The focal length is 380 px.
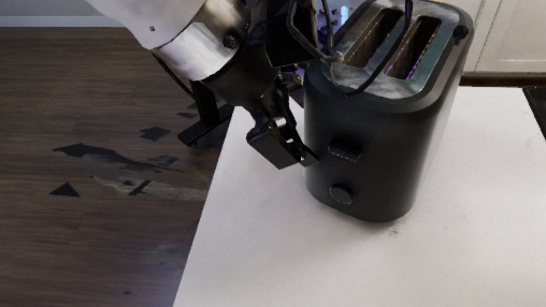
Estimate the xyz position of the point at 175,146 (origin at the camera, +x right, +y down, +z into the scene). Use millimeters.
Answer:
(-482, -35, 1890)

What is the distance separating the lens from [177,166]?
179.9 cm

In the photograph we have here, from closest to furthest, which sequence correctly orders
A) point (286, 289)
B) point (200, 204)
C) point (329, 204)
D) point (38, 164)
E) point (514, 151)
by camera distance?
1. point (286, 289)
2. point (329, 204)
3. point (514, 151)
4. point (200, 204)
5. point (38, 164)

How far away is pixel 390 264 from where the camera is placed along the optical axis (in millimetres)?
444

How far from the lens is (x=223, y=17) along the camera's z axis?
30.5 centimetres

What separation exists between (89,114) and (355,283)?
204.7 centimetres

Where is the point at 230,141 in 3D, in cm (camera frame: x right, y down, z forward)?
(-6.7, -2.0, 60.2)

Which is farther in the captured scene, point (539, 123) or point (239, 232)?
point (539, 123)

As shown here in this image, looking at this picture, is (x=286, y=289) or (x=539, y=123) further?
(x=539, y=123)

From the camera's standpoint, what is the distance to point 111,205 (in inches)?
66.28

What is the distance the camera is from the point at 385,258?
17.70 inches

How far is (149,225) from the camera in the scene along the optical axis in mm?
1595

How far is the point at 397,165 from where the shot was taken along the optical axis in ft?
1.29

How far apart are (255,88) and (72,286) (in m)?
1.43

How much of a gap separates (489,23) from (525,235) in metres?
1.58

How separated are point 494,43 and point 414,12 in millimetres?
1624

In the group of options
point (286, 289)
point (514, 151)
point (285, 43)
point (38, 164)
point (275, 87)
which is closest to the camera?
point (285, 43)

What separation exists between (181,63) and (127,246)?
4.575 ft

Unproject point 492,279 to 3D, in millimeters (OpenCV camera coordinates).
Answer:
(248, 142, 421)

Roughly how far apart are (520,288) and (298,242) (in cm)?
25.3

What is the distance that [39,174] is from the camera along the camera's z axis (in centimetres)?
184.6

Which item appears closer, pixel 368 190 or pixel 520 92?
pixel 368 190

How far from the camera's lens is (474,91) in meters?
0.63
